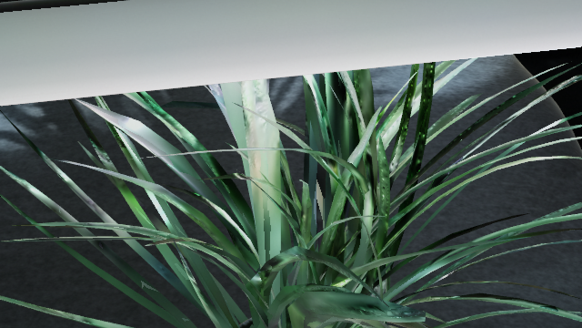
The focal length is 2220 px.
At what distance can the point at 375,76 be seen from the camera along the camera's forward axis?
6.439ft

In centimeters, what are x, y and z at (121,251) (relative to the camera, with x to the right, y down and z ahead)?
(-13.3, 6.9, 173.8)

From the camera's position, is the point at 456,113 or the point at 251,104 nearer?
the point at 251,104

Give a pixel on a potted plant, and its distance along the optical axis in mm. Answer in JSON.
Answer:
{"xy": [341, 183], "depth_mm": 1362}

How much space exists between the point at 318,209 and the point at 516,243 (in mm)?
325

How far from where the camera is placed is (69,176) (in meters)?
1.835

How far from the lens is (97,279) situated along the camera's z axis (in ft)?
5.610

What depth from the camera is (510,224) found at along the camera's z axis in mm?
1774

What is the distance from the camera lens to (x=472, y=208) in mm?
1786

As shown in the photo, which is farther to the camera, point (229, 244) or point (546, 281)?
point (546, 281)

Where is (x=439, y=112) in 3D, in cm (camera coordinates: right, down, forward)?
(12.8, -4.4, 190.9)

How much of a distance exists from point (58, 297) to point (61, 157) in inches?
7.86

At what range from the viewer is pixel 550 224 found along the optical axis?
1786mm

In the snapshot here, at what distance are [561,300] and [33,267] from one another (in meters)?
0.410

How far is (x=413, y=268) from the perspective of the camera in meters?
1.709

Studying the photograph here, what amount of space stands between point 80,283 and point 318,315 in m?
0.387

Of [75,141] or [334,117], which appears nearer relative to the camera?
[334,117]

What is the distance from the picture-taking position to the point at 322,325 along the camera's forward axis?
4.468 feet
